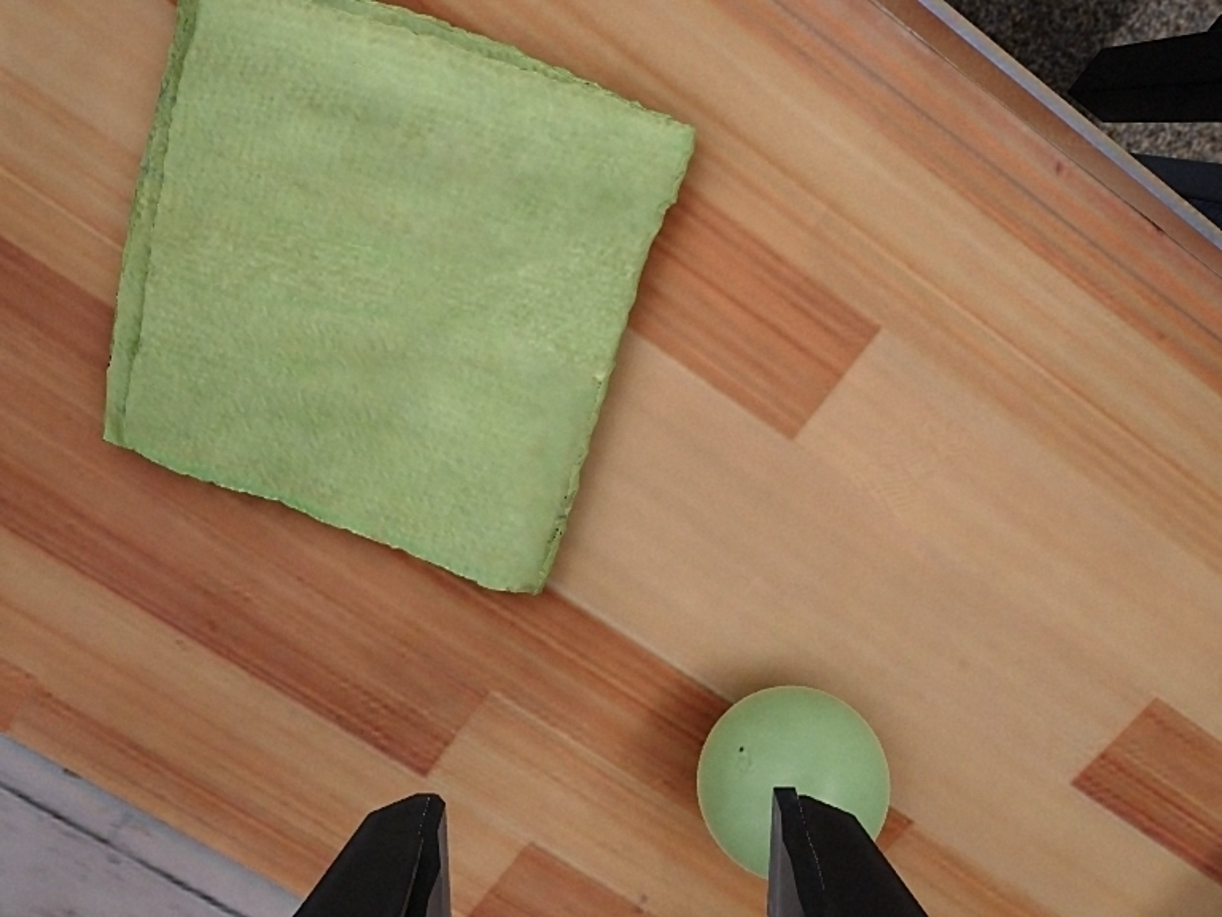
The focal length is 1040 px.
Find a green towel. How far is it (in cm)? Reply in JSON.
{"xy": [422, 199], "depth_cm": 20.3}
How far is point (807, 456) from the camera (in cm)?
22.5
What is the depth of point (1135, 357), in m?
0.217
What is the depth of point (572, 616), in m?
0.238
